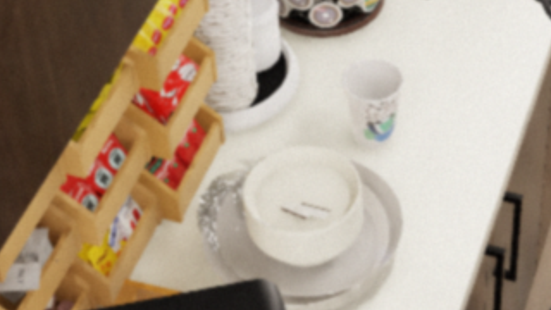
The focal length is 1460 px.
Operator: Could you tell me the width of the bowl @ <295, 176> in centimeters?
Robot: The span of the bowl @ <295, 176> from edge to edge is 15 cm.
